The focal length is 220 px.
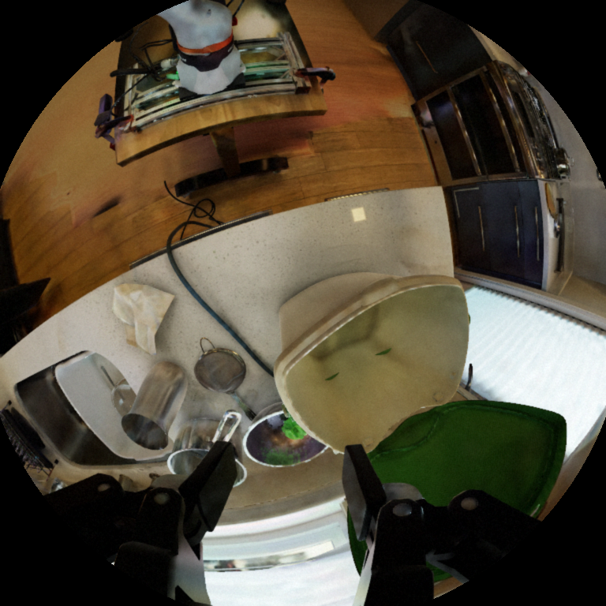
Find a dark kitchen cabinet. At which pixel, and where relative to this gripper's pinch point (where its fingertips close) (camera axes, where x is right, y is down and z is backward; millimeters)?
(503, 252), offset (1407, -419, -1010)

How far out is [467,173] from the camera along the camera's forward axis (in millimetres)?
1053

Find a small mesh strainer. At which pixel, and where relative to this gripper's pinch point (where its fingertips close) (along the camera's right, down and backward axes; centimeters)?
(211,365), offset (-15.6, 4.3, -28.1)

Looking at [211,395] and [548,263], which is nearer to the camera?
[211,395]

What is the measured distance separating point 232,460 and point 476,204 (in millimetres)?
1857

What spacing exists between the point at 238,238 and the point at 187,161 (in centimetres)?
110.2

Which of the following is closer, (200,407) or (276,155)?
(200,407)

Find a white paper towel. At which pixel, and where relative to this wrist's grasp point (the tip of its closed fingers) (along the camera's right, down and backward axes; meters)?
(136,310), offset (-0.270, -0.055, -0.219)

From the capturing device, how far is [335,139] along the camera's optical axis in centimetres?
114.8

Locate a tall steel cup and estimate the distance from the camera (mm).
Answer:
(158, 391), 286 mm

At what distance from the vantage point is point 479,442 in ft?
0.572

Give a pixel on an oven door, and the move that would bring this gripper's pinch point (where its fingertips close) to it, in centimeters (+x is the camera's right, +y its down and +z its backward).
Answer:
[435, 114], offset (96.1, -141.9, -90.7)

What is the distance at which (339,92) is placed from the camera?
1.042 metres

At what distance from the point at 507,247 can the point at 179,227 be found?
5.858 ft

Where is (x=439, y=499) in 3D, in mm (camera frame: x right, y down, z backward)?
(142, 205, -135)

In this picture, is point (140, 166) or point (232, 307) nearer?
point (232, 307)

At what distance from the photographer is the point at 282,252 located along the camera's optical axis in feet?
1.232

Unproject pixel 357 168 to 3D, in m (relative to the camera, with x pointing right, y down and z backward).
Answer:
(0.355, -0.872, -1.236)

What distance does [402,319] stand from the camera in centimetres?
38.0

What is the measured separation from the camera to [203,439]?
355 millimetres

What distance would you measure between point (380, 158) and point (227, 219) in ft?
3.605

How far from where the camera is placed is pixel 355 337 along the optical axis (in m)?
0.454
